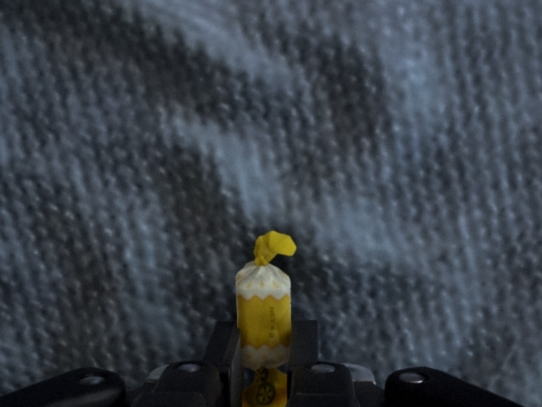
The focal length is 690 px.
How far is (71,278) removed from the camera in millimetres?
200

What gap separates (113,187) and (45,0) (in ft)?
0.174

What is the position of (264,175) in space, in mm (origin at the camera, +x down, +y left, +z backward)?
(-8, 2, -192)

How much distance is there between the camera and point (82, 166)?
0.195 m

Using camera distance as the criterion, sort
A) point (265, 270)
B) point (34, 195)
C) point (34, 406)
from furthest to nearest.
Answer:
1. point (34, 195)
2. point (265, 270)
3. point (34, 406)

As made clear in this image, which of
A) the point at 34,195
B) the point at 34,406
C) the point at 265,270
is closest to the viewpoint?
the point at 34,406

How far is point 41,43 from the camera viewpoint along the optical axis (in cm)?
19.2

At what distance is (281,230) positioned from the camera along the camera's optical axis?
0.626ft

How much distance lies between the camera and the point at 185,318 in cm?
20.0

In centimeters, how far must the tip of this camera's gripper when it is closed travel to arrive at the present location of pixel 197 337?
2.5

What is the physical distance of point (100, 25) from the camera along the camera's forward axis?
0.187 meters

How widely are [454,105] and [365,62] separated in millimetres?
28

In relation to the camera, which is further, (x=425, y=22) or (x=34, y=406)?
(x=425, y=22)

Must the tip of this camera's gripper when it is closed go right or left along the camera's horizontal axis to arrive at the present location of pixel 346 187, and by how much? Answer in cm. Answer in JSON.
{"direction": "right", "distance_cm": 2.2}

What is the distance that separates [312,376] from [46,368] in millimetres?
101

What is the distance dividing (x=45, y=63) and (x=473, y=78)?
0.117m

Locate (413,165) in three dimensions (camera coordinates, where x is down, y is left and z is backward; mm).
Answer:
(-11, -40, -190)

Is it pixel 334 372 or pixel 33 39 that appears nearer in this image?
pixel 334 372

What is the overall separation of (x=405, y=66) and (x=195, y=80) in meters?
0.057

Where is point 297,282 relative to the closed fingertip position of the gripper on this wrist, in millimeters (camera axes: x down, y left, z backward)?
(-19, -8, -8)

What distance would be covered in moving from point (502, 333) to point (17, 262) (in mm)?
140

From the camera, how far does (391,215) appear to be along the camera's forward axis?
192 mm

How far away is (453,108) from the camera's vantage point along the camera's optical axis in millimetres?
187

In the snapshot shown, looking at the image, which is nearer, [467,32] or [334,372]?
[334,372]

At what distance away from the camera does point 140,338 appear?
0.652 ft

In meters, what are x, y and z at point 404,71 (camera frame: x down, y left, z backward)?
(-0.035, -0.036, -0.184)
